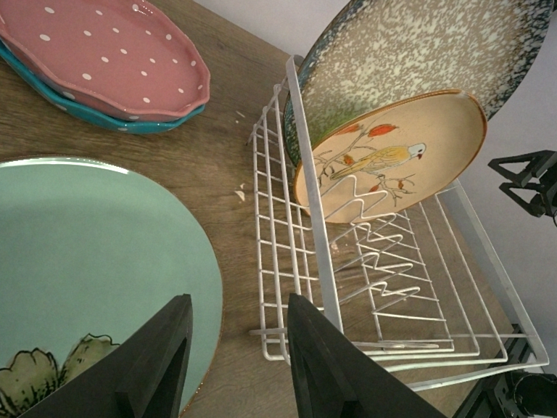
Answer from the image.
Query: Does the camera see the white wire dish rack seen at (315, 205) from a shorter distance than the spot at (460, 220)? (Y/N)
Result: Y
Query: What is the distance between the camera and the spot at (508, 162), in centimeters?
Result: ~53 centimeters
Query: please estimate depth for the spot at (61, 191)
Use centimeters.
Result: ~16 centimeters
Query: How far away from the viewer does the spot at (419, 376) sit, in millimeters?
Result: ~376 millimeters
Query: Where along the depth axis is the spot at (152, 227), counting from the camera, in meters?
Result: ~0.20 meters
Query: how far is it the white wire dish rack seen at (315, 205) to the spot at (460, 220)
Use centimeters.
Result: ~86 centimeters
